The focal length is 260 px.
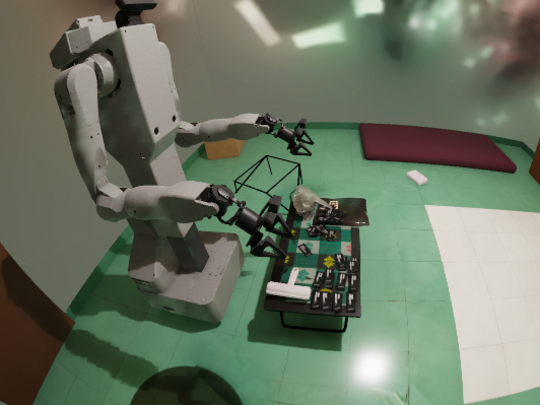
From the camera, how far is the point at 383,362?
3.186 ft

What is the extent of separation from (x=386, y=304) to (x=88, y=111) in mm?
1566

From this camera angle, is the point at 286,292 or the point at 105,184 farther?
the point at 286,292

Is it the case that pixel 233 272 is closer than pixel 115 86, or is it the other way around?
pixel 115 86

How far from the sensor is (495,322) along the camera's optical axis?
939 millimetres

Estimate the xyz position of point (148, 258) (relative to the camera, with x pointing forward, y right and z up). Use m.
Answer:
(1.189, -0.617, -0.276)

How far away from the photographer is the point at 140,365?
1.088m

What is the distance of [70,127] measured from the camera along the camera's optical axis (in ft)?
1.951

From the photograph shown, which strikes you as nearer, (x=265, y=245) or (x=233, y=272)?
(x=265, y=245)

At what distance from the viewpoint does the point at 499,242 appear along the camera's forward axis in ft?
4.477

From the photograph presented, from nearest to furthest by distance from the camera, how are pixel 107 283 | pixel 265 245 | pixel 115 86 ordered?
pixel 265 245 < pixel 115 86 < pixel 107 283

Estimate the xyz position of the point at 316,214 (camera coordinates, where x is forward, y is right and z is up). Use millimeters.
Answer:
(1503, 272, -71)

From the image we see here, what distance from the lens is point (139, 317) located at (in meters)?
1.356

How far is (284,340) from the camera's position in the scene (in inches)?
45.82

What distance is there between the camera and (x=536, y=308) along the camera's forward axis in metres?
0.884

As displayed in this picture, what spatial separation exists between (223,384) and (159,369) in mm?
370

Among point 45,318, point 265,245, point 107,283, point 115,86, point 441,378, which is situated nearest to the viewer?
point 265,245

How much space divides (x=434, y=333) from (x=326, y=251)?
2.459 ft

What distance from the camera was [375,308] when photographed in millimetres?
1225

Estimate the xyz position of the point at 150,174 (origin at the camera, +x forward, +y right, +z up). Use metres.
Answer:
(0.904, -0.451, 0.112)

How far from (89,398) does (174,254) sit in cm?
103.6

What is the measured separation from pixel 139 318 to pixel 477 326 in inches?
78.29

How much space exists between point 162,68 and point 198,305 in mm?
1037
